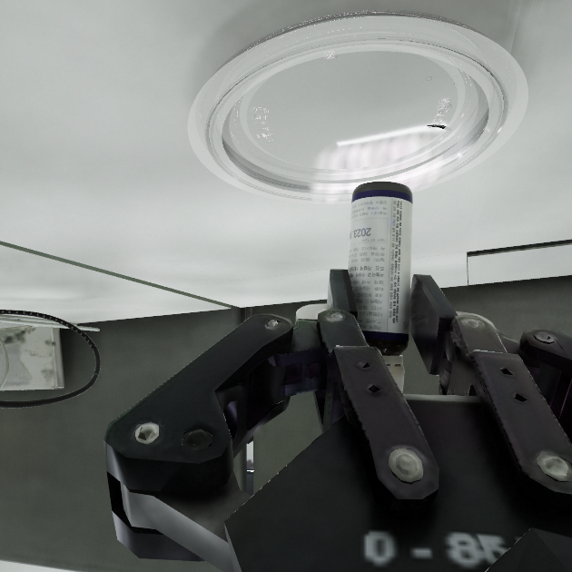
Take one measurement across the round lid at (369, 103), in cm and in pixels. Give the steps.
True span: about 12.4 cm
Endpoints: (188, 134), (525, 77)
Span in pixels = sqrt((525 - 188)^2 + (134 - 77)^2) = 342 px
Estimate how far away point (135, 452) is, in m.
0.077
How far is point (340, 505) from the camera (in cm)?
7.3
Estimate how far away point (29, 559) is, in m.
0.745
